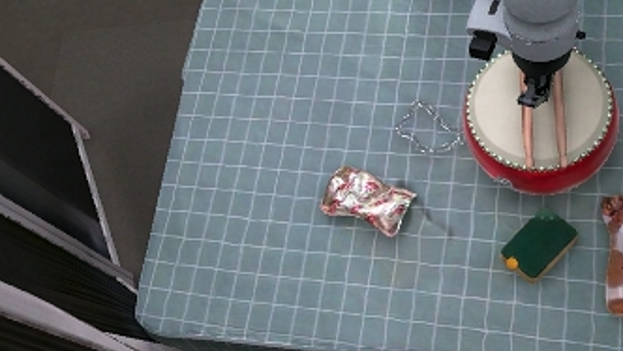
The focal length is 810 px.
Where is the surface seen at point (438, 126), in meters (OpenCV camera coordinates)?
(0.222, -0.086, 1.425)

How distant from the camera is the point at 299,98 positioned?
151.8 cm

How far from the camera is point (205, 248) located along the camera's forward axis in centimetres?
145.4

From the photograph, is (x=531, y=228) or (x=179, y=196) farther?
(x=179, y=196)

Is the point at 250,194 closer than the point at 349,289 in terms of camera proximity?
No

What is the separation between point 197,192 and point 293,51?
1.073 ft

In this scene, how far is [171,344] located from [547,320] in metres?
0.657

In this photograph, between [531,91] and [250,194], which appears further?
[250,194]

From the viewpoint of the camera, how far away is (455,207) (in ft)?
4.476

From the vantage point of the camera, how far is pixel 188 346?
57.72 inches

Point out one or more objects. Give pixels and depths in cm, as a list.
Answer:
- red drum [486, 115]: 126.7 cm
- wooden drumstick [528, 132]: 122.3 cm
- clear plastic chain [408, 136]: 142.5 cm
- shiny foil packet [376, 198]: 138.2 cm

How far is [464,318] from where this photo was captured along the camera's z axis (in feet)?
4.245

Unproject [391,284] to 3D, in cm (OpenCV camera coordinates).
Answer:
(13.1, 17.8, 134.4)

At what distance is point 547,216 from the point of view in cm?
128.9

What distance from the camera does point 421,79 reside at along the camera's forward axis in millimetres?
1469

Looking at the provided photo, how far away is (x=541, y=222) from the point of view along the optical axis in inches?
50.67

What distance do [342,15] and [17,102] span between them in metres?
0.982

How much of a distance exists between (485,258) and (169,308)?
54.7cm
